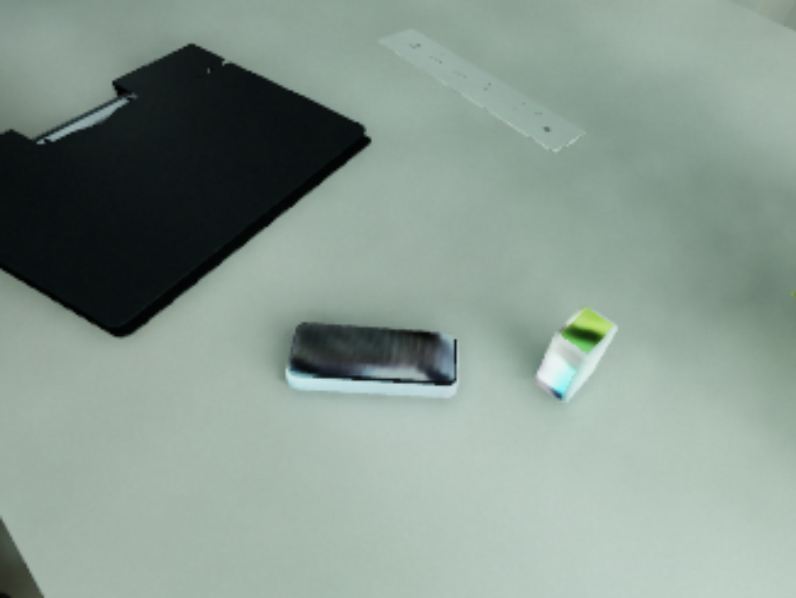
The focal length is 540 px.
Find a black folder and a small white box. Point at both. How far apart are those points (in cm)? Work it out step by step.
Black folder: at (179, 142), depth: about 51.5 cm
Small white box: at (565, 377), depth: about 39.0 cm
Gap across the image: about 40.3 cm
Depth gap = 51.5 - 39.0 = 12.5 cm
Straight-line distance = sqrt(gap across the image^2 + depth gap^2) = sqrt(40.3^2 + 12.5^2) = 42.2 cm
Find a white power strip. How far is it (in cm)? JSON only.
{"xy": [526, 113], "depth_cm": 64.3}
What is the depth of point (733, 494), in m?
0.384
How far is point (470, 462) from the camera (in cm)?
37.4
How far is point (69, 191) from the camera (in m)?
0.459
